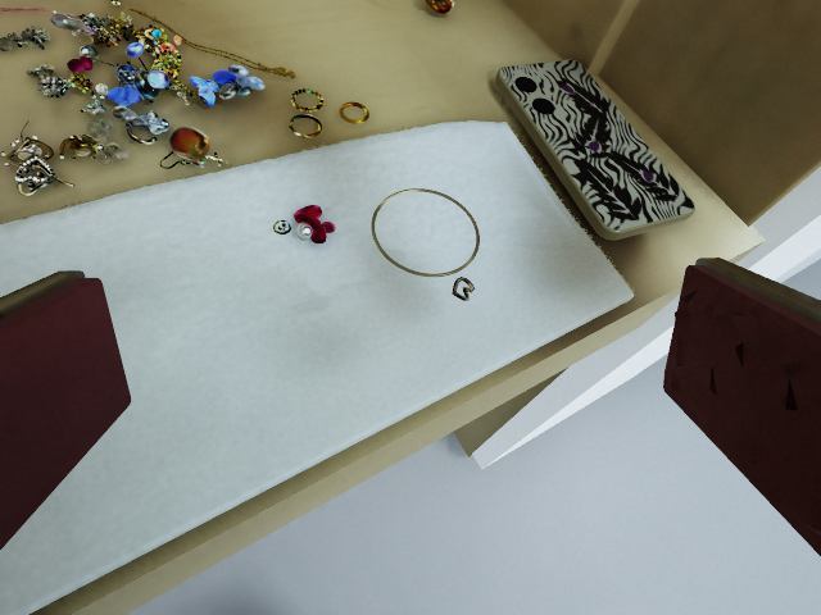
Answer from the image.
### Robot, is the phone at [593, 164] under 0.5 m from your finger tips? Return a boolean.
true

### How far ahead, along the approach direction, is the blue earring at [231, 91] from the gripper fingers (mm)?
272 mm

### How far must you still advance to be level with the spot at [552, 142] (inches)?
12 in

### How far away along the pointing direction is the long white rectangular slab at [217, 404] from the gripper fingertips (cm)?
12 cm

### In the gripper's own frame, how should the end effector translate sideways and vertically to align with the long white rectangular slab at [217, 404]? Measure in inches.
left by 3 in, then down by 3 in

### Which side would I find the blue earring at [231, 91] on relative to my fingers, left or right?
left

